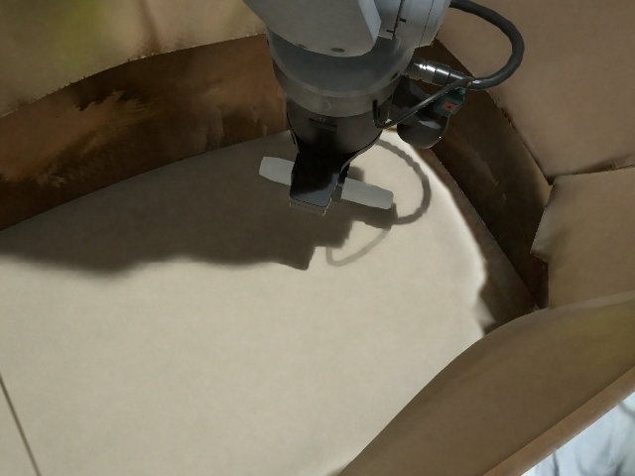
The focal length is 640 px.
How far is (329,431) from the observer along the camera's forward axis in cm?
48.4

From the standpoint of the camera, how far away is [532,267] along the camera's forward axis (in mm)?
540

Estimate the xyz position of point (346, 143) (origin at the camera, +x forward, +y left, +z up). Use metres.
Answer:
(0.409, -0.019, 0.060)

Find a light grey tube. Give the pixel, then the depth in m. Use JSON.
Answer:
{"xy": [368, 193], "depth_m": 0.550}

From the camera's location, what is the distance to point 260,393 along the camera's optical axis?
490mm

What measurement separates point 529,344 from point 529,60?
0.637ft

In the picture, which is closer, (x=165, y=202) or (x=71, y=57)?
(x=71, y=57)

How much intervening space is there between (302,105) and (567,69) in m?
0.17

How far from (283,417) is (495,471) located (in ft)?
0.92

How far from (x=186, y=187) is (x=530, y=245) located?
295 mm

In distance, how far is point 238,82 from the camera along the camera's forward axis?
525 millimetres

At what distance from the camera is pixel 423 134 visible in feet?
1.33

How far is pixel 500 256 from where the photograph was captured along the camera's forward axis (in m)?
0.57

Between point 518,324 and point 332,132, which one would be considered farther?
point 332,132

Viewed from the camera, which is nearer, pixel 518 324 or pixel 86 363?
pixel 518 324

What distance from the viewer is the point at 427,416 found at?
31.1 cm

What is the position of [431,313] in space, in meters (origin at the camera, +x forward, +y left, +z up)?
(0.536, -0.095, -0.063)

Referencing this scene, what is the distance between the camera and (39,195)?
0.51 meters
